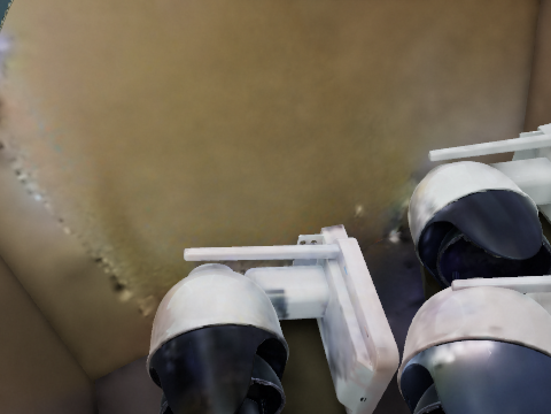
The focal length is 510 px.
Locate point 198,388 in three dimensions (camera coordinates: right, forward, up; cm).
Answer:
(-5.6, 36.1, -12.9)

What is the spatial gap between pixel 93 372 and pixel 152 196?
0.773 ft

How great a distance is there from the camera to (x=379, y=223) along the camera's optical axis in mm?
656

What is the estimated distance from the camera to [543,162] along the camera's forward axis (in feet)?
1.855

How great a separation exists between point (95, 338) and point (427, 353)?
36.5cm

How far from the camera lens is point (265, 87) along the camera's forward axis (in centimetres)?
48.3

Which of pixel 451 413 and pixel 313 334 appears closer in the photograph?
pixel 451 413

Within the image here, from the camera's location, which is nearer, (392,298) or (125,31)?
(125,31)

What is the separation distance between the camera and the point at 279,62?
0.475 metres

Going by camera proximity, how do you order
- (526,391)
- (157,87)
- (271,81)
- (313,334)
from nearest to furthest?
1. (526,391)
2. (157,87)
3. (271,81)
4. (313,334)

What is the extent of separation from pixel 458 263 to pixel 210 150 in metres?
0.279

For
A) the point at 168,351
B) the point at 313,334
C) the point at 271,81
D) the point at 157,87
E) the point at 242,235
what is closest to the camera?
the point at 168,351

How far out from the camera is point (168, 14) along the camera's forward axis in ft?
1.362

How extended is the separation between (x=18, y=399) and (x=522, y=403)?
0.347 metres

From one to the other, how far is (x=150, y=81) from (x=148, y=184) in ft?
0.331

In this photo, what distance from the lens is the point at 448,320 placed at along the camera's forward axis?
361 millimetres

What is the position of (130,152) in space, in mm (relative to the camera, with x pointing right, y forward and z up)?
(-132, 456, 50)

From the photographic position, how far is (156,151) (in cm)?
46.7

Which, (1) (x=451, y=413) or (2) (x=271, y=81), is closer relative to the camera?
(1) (x=451, y=413)

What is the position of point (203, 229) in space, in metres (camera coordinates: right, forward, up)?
(-0.077, 0.538, -0.024)

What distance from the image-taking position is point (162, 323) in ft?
1.355

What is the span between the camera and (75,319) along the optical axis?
0.525 m

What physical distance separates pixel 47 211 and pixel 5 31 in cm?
15.6
